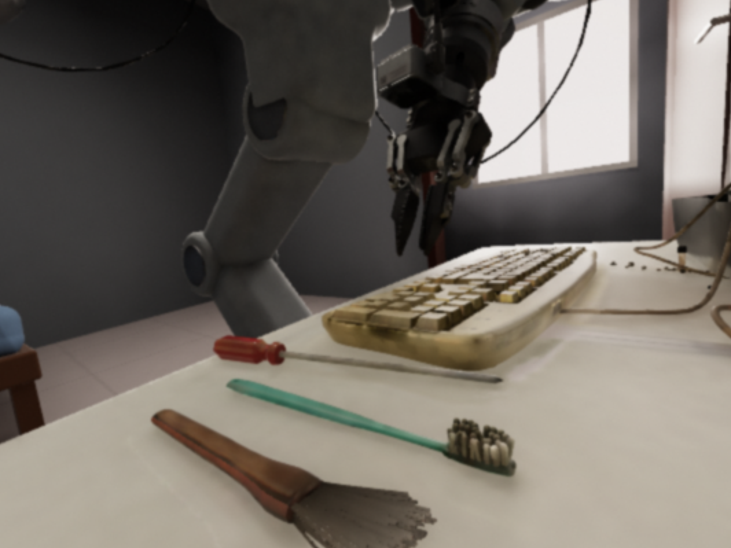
Taking the green toothbrush at (491, 449) as the reference, the cream keyboard at (456, 322) is farther away by 0.109 meters.
Looking through the camera, the red handled screwdriver at (239, 349) is about 0.249 meters away.
The distance from the camera to the brown handled brush at (366, 540) is 0.095 meters.
From the lens, the surface at (430, 217) is about 0.281 meters away.
Taking the surface at (419, 165) as the reference, the surface at (679, 70) is farther away by 1.021 meters.
Between the surface at (679, 59) and the surface at (271, 390), the more distant from the lens is the surface at (679, 59).
